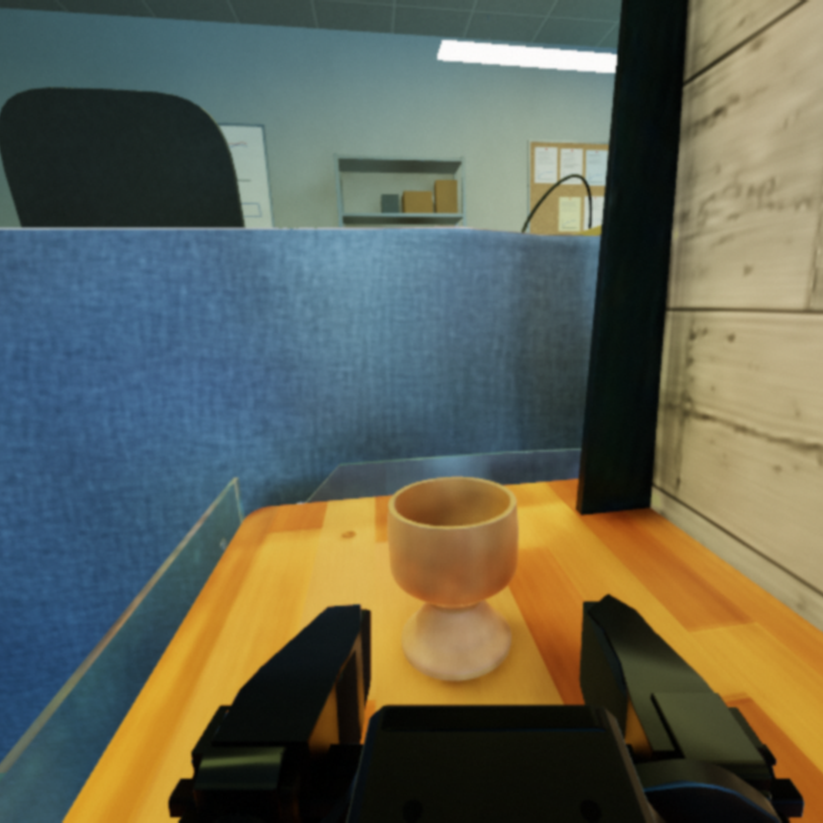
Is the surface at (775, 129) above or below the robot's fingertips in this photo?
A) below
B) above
B) above
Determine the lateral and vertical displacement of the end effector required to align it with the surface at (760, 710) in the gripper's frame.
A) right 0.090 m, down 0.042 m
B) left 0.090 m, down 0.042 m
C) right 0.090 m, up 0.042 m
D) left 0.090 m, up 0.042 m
A) right 0.090 m, down 0.042 m
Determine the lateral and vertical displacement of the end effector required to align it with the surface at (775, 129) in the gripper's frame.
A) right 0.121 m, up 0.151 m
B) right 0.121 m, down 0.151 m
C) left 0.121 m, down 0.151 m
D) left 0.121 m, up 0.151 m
A) right 0.121 m, up 0.151 m
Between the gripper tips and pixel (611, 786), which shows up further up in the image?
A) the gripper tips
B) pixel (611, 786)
A) the gripper tips
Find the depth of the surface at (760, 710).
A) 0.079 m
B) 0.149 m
B) 0.149 m
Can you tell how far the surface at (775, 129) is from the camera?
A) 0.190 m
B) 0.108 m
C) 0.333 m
A) 0.190 m
